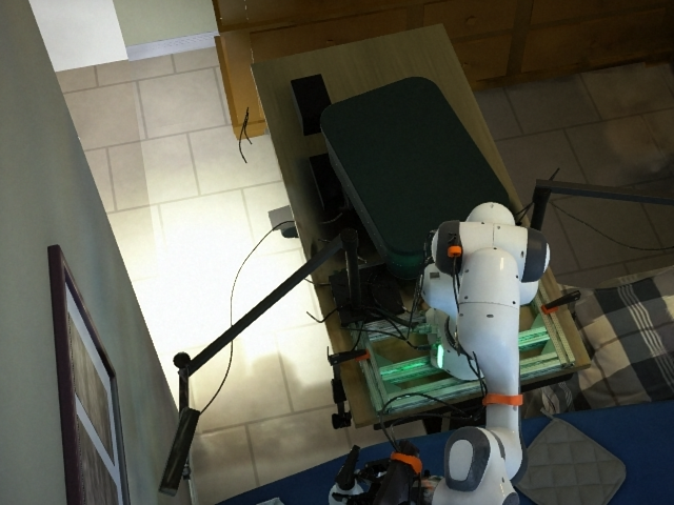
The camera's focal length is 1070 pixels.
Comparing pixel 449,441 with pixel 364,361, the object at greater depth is pixel 364,361.
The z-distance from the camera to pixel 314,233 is 2.89 m.
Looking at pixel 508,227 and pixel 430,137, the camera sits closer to pixel 508,227.
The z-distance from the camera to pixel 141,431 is 2.35 m.
